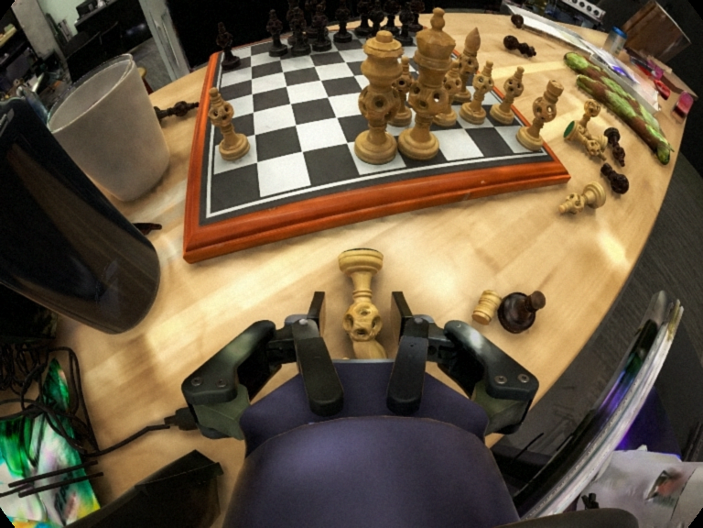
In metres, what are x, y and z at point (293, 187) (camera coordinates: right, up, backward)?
(-0.045, 0.059, -0.219)

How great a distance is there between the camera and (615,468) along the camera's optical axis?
186 millimetres

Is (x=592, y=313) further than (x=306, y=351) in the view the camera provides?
Yes

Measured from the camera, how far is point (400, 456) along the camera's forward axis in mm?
46

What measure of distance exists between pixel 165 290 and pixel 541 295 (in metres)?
0.279

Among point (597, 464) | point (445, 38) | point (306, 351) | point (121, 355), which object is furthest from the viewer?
point (597, 464)

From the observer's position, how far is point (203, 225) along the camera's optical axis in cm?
20.4

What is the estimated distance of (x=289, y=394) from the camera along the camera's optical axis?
0.094m

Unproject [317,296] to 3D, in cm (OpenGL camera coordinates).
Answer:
(-2.1, -1.9, -17.4)

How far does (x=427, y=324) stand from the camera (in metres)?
0.139

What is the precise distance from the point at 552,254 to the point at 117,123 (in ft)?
1.271

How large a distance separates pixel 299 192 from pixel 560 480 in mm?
426

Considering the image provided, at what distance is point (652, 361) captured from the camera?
9.99 inches

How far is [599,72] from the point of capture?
37.3cm

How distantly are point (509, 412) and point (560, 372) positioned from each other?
0.451ft

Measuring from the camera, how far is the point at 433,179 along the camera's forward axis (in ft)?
0.737

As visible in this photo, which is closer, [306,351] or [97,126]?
[306,351]
